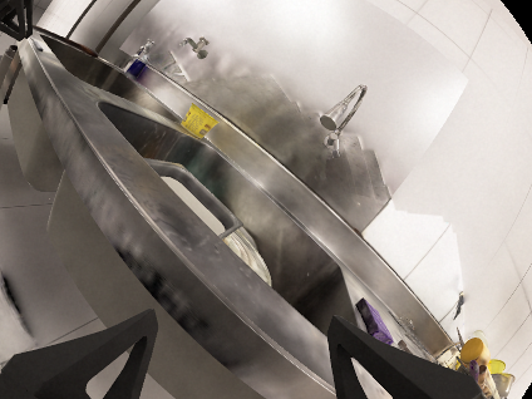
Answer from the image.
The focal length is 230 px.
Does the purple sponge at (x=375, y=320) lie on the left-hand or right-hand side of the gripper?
Relative to the gripper, the purple sponge at (x=375, y=320) is on the right.
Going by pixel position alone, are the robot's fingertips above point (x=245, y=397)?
Yep.
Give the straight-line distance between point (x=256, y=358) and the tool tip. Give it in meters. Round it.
The distance from the fingertips to point (x=256, y=358) is 0.07 meters.
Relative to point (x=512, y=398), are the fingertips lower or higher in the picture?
The fingertips are higher in the picture.
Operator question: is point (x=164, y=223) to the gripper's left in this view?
yep
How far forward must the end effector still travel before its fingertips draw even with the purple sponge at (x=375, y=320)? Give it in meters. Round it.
The fingertips would draw even with the purple sponge at (x=375, y=320) after a forward move of 0.20 meters.
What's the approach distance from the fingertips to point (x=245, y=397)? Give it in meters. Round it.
Counting only the direction the gripper points, point (x=245, y=397) is ahead of the jaw tips by 0.09 meters.
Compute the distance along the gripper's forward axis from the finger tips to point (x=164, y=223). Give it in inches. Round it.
The fingertips would draw even with point (x=164, y=223) after a forward move of 4 inches.
